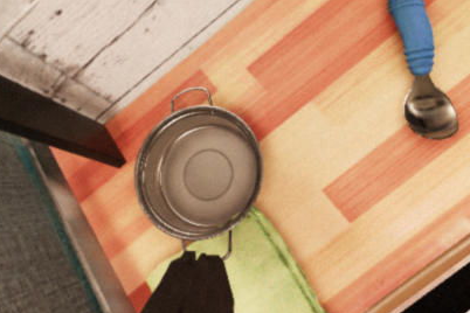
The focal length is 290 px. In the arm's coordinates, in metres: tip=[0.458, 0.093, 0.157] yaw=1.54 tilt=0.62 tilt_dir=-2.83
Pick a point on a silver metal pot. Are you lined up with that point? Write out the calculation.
Silver metal pot: pixel (215, 168)
Spot straight below the gripper: (228, 254)
Gap right in the picture ≈ -0.017 m
Gap up in the picture ≈ 0.064 m
Picture right, in the arm's axes = (cos(yaw), sin(yaw)) = (cos(1.54), sin(1.54)) = (0.031, 1.000)
Picture up, in the arm's axes = (-sin(yaw), cos(yaw)) = (-1.000, 0.031)
Move = gap right × picture right + gap up × picture up = -0.017 × (0.031, 1.000) + 0.064 × (-1.000, 0.031) = (-0.065, -0.015) m
Target = tip + move = (0.458, 0.093) + (-0.065, -0.015) = (0.393, 0.078) m
Length of the move = √((-0.065)² + (-0.015)²) = 0.067 m
Lined up (within 0.02 m)? 0.067 ≥ 0.02, so no
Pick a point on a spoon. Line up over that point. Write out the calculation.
Spoon: pixel (426, 111)
Spot straight below the gripper: (228, 254)
Gap right in the picture ≈ 0.140 m
Gap up in the picture ≈ 0.098 m
Picture right, in the arm's axes = (cos(yaw), sin(yaw)) = (cos(1.54), sin(1.54)) = (0.031, 1.000)
Picture up, in the arm's axes = (-sin(yaw), cos(yaw)) = (-1.000, 0.031)
Move = gap right × picture right + gap up × picture up = 0.140 × (0.031, 1.000) + 0.098 × (-1.000, 0.031) = (-0.094, 0.143) m
Target = tip + move = (0.458, 0.093) + (-0.094, 0.143) = (0.364, 0.236) m
Length of the move = √((-0.094)² + 0.143²) = 0.171 m
Lined up already (within 0.02 m)? 0.171 ≥ 0.02, so no
